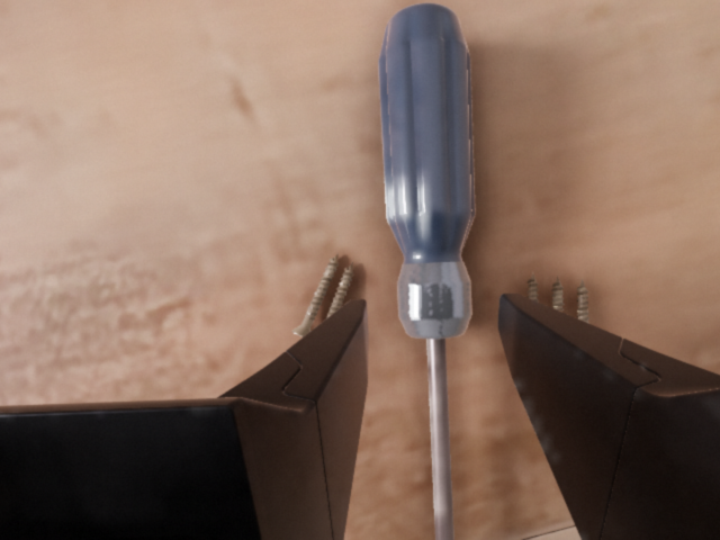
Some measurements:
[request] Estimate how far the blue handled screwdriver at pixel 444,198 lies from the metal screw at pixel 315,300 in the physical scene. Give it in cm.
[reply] 5.4 cm.
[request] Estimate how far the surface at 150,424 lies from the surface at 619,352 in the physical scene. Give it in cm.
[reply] 6.8 cm.
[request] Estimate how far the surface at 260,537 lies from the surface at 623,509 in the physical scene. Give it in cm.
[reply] 5.3 cm.
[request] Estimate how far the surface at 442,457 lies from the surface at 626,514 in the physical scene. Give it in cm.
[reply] 7.2 cm.
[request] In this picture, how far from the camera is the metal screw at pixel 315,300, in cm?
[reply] 14.1 cm.
